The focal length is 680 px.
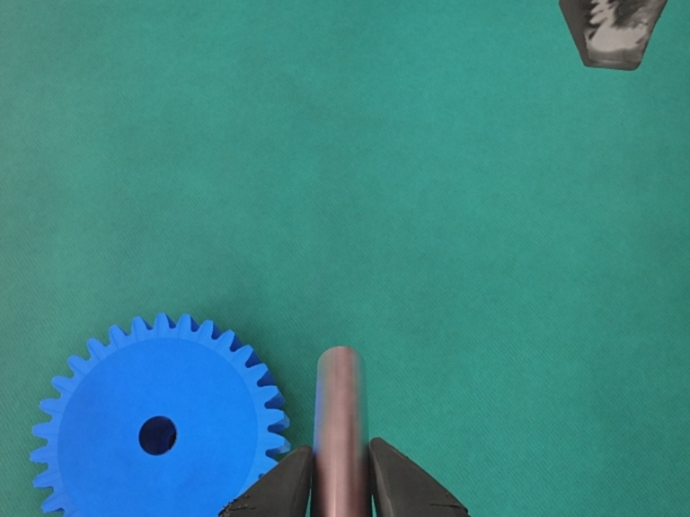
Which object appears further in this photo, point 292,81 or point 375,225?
point 292,81

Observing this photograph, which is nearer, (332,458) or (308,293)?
(332,458)

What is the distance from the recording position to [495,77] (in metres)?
0.370

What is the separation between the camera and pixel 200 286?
0.330m

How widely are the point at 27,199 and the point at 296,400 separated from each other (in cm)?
17.1

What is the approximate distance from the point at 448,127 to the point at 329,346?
13.3 centimetres

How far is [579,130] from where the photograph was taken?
360 millimetres

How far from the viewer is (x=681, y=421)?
0.310m

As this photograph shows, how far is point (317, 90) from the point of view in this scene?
1.204ft

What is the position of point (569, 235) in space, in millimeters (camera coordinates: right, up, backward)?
(112, 11, -340)

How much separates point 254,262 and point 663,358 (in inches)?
7.86

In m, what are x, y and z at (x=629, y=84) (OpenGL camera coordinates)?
(0.154, 0.094, -0.369)

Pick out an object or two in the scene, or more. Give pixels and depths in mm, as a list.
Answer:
- metal cylinder (342,430): 142 mm
- blue gear (125,468): 258 mm

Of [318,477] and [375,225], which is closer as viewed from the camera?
[318,477]

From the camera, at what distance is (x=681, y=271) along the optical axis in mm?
334

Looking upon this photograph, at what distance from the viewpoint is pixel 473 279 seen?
0.332 metres

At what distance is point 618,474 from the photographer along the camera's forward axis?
0.303 m

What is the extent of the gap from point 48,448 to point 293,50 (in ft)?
0.772
